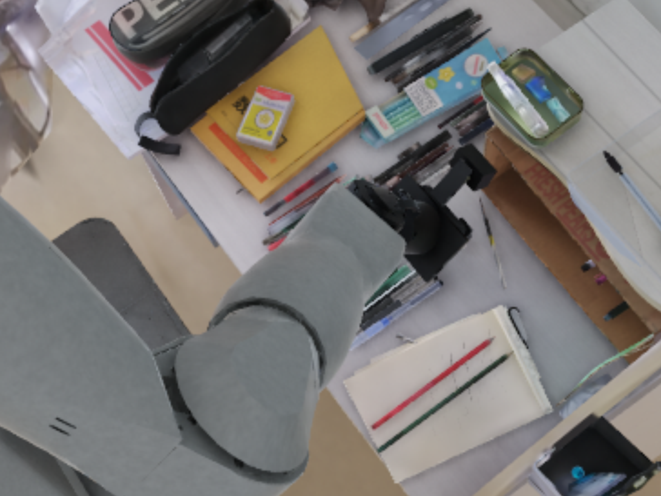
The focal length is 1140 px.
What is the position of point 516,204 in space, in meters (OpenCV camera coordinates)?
(0.219, -0.051, 1.343)

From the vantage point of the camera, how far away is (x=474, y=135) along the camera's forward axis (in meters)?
1.38

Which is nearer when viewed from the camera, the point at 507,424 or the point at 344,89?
the point at 507,424

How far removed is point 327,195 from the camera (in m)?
1.01

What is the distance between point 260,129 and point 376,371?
13.21 inches

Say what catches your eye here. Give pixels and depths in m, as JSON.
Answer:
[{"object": "cream notepad", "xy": [411, 364], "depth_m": 1.276}, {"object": "clear plastic tray", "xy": [592, 175], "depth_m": 1.170}]

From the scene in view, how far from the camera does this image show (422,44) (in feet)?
4.72

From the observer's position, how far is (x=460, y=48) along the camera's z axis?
1437mm

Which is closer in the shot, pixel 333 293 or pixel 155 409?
pixel 155 409

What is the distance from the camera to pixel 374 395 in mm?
1266

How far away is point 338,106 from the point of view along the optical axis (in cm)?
140.9

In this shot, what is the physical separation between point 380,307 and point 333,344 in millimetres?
473

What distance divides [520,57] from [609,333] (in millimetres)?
320

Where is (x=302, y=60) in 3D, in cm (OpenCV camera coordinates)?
(-3.6, -23.6, 144.2)

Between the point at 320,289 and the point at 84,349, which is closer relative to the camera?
the point at 84,349

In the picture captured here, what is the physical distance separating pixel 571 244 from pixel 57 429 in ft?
2.65

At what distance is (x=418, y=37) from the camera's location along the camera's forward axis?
4.724 ft

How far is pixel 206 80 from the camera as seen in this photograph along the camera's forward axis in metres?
1.39
